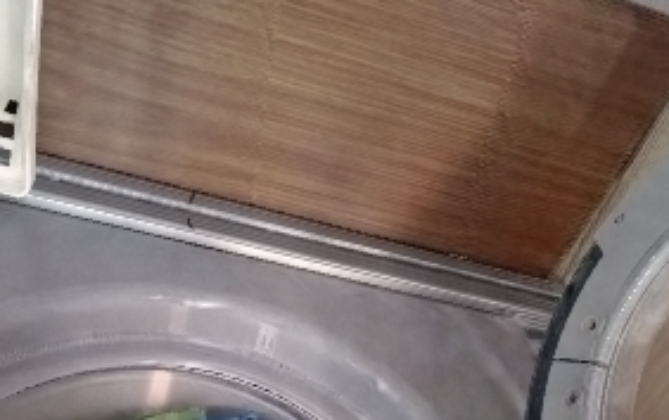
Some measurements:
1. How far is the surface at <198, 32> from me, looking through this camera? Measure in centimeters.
34.6 cm
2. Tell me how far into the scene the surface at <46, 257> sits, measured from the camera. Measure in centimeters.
32.2 cm
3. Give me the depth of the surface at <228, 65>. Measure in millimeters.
356 mm
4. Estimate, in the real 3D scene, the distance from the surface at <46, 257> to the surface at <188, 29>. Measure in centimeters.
13.6 cm
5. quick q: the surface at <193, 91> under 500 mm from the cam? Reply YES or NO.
YES
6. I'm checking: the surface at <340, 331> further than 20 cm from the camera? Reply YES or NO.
YES
